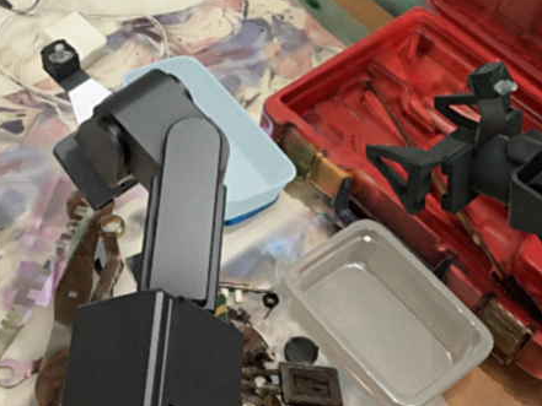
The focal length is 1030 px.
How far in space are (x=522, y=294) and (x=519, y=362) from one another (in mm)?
72

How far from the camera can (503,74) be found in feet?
3.032

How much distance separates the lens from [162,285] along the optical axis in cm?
70.2

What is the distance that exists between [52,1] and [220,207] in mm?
595

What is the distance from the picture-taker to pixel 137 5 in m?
1.258

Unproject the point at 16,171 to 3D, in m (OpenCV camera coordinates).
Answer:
(-0.272, -0.035, 1.080)

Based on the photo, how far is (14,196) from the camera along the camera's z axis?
1.060 m

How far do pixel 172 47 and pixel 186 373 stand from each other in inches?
25.26

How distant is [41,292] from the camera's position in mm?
981

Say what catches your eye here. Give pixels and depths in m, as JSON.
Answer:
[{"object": "rusty ring wrench", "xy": [103, 288], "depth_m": 0.996}, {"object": "translucent plastic tray", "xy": [417, 331], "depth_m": 1.050}]

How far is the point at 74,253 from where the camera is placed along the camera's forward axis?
1016mm

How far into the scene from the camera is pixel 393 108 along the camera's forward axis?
121.3 centimetres

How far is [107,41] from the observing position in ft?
3.984

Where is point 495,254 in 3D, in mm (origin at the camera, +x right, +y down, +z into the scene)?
(232, 54, 1101)
